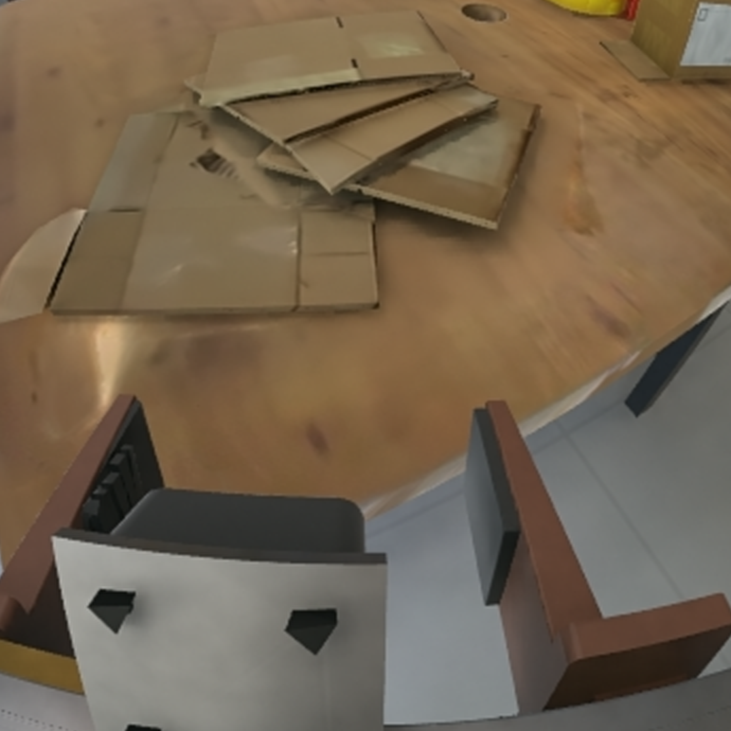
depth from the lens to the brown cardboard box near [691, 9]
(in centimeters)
42 centimeters or so.
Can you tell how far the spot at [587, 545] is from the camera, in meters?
Looks like 1.03 meters.
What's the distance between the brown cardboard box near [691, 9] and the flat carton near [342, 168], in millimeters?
That's roughly 377 millimeters.
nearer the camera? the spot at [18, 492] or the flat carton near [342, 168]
The spot at [18, 492], by the look of it.
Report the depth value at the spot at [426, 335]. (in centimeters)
Roughly 32 centimeters.
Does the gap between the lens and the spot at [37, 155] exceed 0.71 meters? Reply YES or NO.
NO
